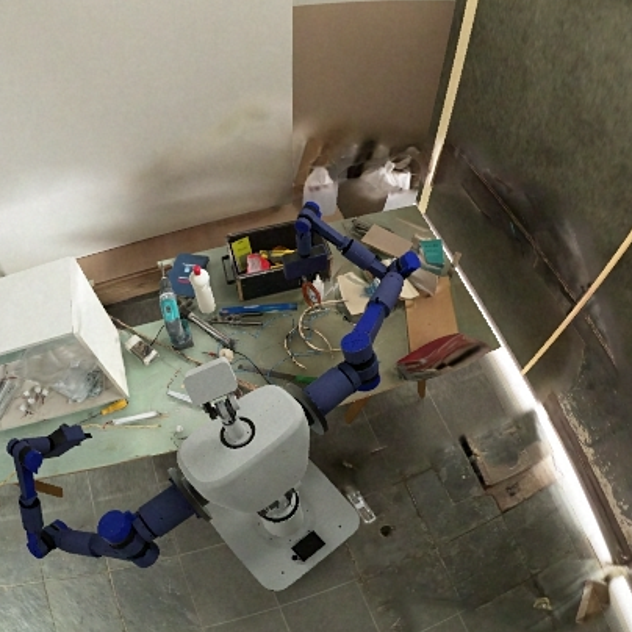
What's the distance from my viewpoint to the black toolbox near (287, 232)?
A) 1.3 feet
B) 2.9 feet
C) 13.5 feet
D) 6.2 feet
D
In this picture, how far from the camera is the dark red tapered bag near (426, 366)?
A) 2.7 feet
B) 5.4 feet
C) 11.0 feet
B
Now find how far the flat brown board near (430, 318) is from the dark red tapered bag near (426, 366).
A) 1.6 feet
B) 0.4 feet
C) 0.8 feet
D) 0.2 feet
C
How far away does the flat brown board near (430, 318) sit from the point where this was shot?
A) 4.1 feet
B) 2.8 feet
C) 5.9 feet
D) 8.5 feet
C
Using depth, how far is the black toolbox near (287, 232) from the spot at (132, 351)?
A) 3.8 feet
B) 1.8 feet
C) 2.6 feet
C
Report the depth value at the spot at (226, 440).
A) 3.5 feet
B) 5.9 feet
A
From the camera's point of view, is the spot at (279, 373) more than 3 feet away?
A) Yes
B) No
A
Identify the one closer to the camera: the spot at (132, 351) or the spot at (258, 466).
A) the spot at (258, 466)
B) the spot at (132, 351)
A
